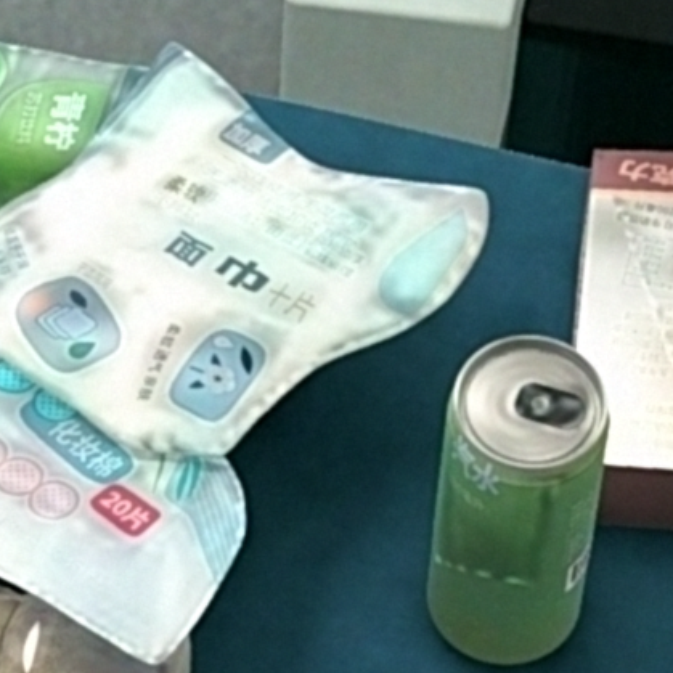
What is the depth value of the chocolate milk carton at (638, 339)? I need it in feet. Answer: 5.7
What is the depth value of the green drink can at (551, 413)? I need it in feet. Answer: 5.3
What is the depth value of point (652, 408)? I need it in feet. Answer: 5.7
What is the depth value of point (556, 402)? I need it in feet. Answer: 5.3
What is the depth value of point (383, 259)? I need it in feet. Answer: 5.6
